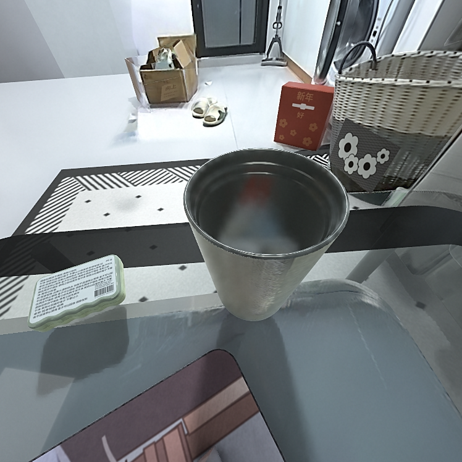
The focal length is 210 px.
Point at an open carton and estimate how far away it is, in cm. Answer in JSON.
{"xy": [158, 84], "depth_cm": 155.5}
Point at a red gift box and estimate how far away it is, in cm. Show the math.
Pixel: (308, 113)
Opposite edges: (277, 111), (329, 119)
Apparent size = √((329 − 277)² + (119 − 111)²) = 53 px
Physical size ≈ 26.0 cm
Distance = focal length × physical size / apparent size = 210 × 26.0 / 53 = 103.0 cm
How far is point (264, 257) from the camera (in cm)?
8.7
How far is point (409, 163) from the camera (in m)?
0.706
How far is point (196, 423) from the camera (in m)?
0.149
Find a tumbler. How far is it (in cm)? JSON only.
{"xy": [233, 188], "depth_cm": 15.7}
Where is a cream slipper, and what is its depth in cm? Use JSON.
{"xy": [220, 111], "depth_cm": 152.4}
